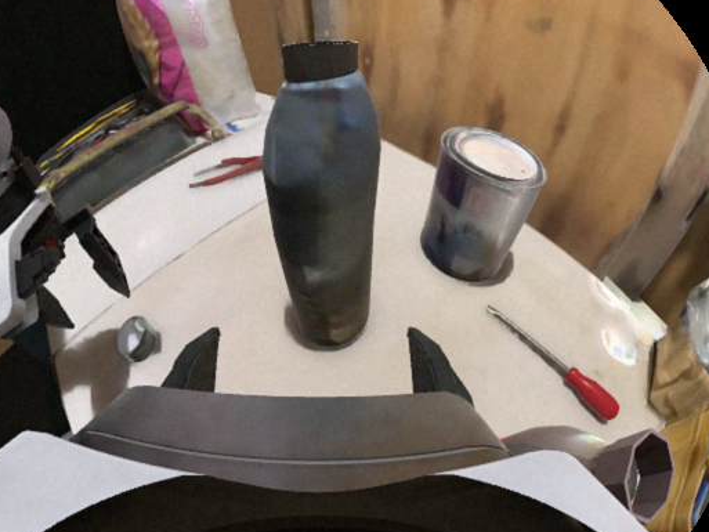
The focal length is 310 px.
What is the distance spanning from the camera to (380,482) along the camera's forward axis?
0.015m

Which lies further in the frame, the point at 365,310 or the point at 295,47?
the point at 365,310

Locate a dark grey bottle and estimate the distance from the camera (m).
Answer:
[310,235], 0.176 m

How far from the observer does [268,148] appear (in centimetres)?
15.4

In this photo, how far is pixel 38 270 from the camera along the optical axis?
9.6cm

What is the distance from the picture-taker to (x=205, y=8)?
34.6 cm

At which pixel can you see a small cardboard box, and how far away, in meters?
(658, 365), 0.230 meters

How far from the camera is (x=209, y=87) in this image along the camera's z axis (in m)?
0.458

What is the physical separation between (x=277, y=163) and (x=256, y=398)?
0.147 metres

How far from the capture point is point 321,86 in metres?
0.132

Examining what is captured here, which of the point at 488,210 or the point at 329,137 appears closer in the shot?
the point at 329,137

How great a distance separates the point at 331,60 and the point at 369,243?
122mm

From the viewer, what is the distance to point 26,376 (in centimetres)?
81.3

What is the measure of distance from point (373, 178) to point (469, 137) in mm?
178

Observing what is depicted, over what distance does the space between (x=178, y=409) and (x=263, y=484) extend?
1.2cm

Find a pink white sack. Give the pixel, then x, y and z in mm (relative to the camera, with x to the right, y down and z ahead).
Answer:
(187, 38), at (-267, -398, 362)

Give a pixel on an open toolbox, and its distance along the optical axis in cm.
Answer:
(105, 183), 42.6 cm

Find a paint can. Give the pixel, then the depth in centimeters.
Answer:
(477,245), 28.5 centimeters

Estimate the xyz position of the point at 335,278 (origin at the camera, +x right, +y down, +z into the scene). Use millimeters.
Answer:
(-13, 8, 204)

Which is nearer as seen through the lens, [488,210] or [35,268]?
[35,268]

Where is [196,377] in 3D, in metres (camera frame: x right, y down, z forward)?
(-0.057, 0.040, 0.095)

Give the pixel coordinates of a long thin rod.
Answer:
[165, 111]

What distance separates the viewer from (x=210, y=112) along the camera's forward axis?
492mm
